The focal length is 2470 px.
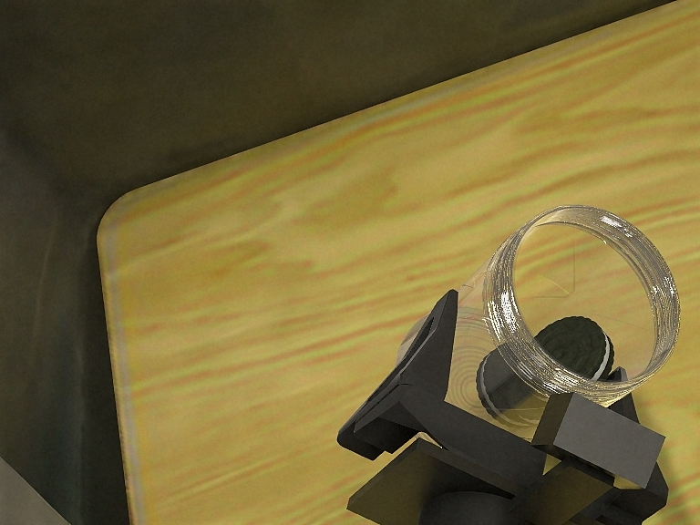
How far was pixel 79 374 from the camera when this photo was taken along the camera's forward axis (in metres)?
1.338

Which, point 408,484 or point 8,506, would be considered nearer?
point 408,484

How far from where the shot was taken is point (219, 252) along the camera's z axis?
1291mm

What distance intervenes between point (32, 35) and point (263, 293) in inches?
7.75

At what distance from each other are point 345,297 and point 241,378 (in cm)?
6.7

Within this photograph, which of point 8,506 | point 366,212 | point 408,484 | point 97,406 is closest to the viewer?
point 408,484

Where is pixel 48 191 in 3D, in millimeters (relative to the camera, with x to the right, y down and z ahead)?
(-158, -37, 1301)

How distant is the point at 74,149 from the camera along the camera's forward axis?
1.284 metres

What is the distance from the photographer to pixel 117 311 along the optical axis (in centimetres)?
129.7

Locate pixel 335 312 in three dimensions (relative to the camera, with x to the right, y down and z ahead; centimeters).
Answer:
(-0.7, 2.5, 124.8)

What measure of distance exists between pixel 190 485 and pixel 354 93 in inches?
8.73

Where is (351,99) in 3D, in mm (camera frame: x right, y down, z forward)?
(1, -85, 1292)

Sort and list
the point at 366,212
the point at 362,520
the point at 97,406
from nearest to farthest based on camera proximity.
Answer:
the point at 362,520, the point at 366,212, the point at 97,406

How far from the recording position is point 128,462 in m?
1.253

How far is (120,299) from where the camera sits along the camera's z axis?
4.265 feet

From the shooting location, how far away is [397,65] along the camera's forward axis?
127.1 centimetres

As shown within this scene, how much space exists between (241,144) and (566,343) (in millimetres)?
276

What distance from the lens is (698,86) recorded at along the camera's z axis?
123.0 cm

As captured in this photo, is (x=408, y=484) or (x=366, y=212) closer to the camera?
(x=408, y=484)

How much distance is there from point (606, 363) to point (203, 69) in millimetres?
276

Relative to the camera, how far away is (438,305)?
1078 millimetres

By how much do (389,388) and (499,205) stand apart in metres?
0.243

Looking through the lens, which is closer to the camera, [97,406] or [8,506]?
[8,506]
